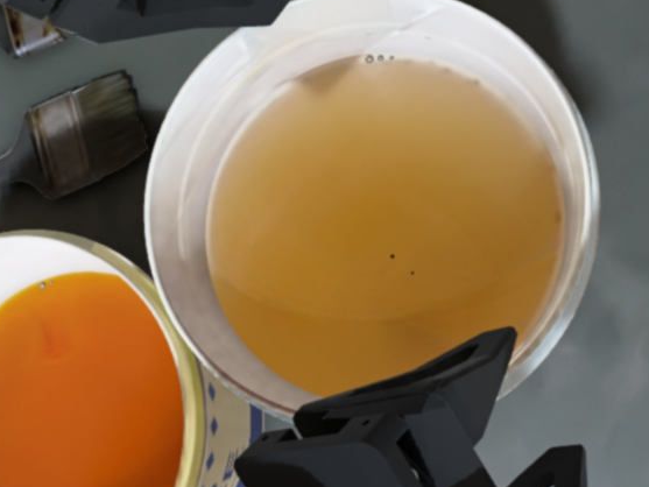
Operator: Work out how far the grey handled pastry brush at column 47, row 153 is from the camera's viewpoint.
1: 352 mm
2: 1000 mm
3: 1685 mm
4: 593 mm
Robot: 4
Operator: Give the 3D distance separating the grey handled pastry brush at column 47, row 153 and the spot at column 569, row 50.
1: 329 mm
2: 588 mm
Robot: 1
Operator: Is distance camera to the spot at column 612, row 417 smaller than 220 mm?
1: Yes
2: No
Robot: 2
Operator: Which one's further back, the spot at column 25, row 305 or the spot at column 21, row 235?
1: the spot at column 21, row 235
2: the spot at column 25, row 305
Robot: 2
Operator: So how far away from us is the spot at column 111, row 336 in this picture?
1: 236 mm
2: 967 mm
3: 478 mm
Robot: 3
